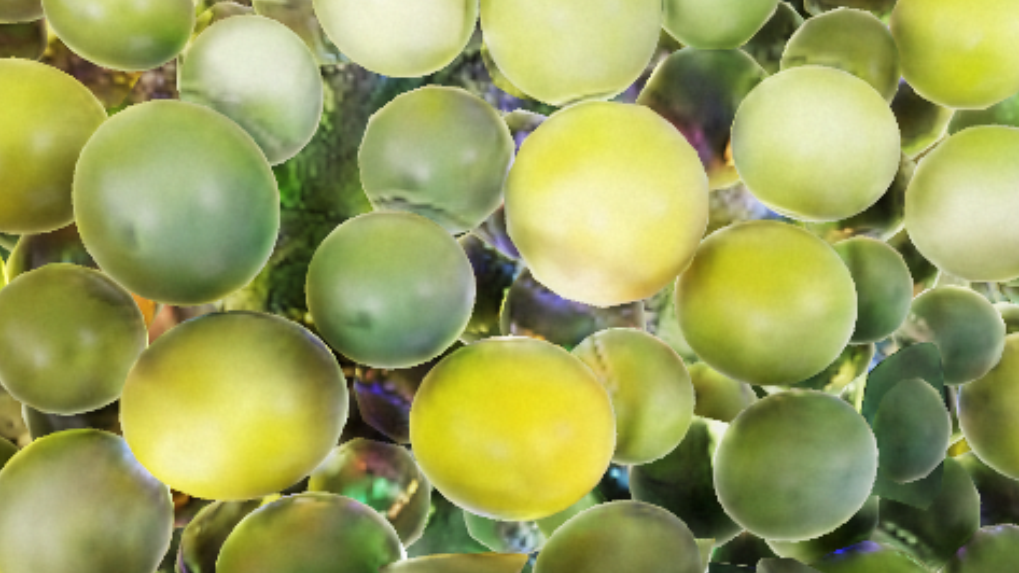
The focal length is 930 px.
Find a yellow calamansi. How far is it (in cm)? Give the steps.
Position in the image: (503, 390)
Edge pixels: (409, 428), (615, 428)
Span in the image = 615 − 409 = 206 px
Physical span ≈ 2.3 cm
Distance from the camera = focal length × physical span ÷ span in the image = 930 × 2.3 ÷ 206 = 10.4 cm
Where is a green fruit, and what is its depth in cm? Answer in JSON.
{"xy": [593, 567], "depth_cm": 10.5}
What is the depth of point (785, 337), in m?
0.110
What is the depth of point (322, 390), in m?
0.104
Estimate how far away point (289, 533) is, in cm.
10.3
